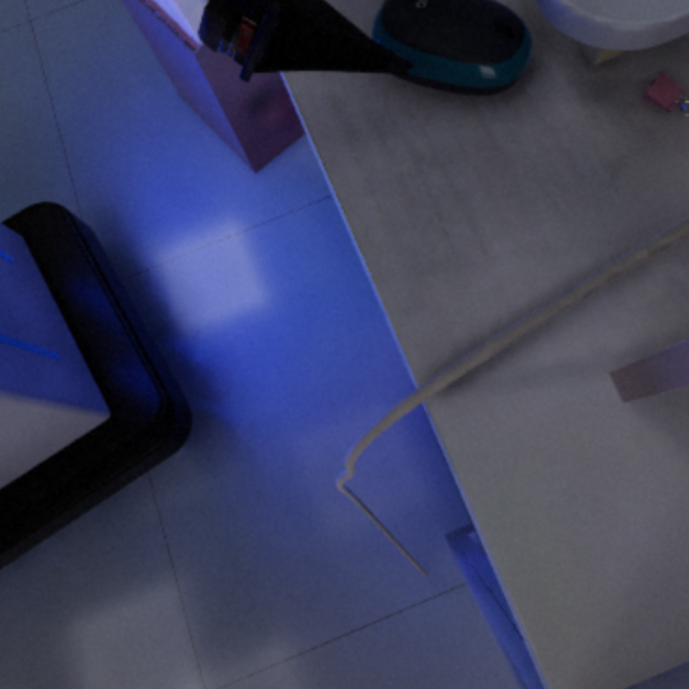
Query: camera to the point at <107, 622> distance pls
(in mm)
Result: 992 millimeters.
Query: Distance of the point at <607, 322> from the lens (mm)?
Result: 265 millimeters.
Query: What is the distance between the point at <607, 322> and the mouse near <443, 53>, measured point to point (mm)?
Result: 170 millimeters.
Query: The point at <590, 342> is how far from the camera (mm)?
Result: 263 millimeters.
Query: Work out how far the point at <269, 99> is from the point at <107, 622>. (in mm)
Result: 1017 millimeters.
